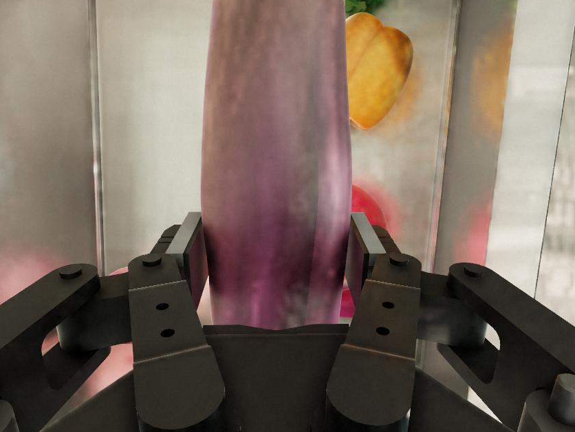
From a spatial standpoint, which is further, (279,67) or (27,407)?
(279,67)

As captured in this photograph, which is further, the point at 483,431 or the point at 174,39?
the point at 174,39

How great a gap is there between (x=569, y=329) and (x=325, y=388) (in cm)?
5.4

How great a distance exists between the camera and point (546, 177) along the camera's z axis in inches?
6.84

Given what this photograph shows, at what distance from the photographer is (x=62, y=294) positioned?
0.097 m

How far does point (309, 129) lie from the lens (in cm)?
12.0

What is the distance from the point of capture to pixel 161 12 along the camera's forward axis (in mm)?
421

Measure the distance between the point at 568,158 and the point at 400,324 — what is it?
34.8 cm

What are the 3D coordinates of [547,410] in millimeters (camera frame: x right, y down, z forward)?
(47, 35, 75)

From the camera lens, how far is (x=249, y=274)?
12.7cm

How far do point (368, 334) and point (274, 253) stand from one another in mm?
53

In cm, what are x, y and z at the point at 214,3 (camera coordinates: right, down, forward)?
(-2.2, -6.5, 13.0)

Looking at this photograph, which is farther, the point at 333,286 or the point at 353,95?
the point at 353,95

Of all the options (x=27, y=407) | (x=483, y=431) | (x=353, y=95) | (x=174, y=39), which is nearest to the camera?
(x=483, y=431)

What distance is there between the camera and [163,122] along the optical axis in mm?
439

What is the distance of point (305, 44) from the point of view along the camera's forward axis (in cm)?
11.7

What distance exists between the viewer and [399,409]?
57 millimetres

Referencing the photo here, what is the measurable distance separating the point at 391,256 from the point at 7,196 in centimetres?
37.6

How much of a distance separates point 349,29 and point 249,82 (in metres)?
0.229

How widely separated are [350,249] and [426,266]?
27.4 cm

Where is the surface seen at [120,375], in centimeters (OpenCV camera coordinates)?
(-15.4, 14.7, 39.1)

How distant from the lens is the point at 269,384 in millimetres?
72

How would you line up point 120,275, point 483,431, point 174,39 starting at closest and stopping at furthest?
point 483,431, point 120,275, point 174,39
